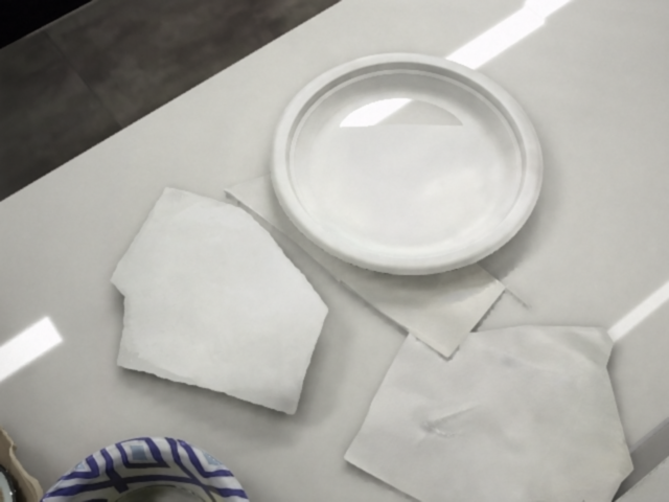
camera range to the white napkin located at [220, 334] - 53.8 centimeters
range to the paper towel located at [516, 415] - 51.6 centimeters
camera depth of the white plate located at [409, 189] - 60.9 centimeters
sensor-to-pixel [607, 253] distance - 57.8 centimeters
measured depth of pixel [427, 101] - 65.4 centimeters
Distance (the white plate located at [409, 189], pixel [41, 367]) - 32.4 centimeters
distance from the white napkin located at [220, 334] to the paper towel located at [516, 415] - 22.4 centimeters
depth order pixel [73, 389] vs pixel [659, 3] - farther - pixel [659, 3]
